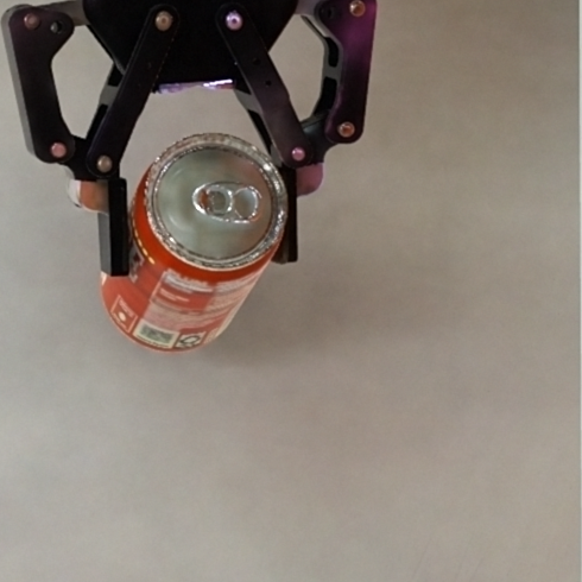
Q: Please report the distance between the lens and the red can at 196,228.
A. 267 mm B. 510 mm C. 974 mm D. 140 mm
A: C
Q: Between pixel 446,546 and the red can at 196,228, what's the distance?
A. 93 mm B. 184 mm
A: B
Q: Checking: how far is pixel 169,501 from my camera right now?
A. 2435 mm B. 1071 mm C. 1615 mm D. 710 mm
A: B
